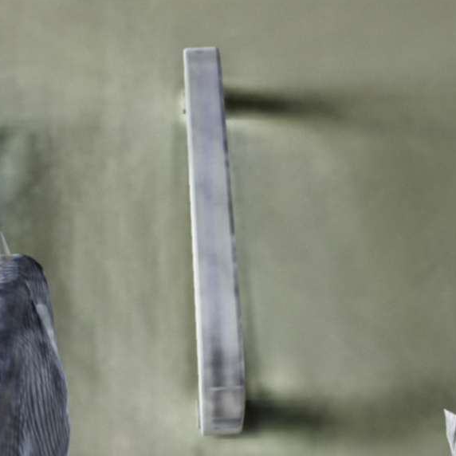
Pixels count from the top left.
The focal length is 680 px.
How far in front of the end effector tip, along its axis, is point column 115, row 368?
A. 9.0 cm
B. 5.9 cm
B
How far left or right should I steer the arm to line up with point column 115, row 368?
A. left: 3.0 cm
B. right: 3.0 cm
A
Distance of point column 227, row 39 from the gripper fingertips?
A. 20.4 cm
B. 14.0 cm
B
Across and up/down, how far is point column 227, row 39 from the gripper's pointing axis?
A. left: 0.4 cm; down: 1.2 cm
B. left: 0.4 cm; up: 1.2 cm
B
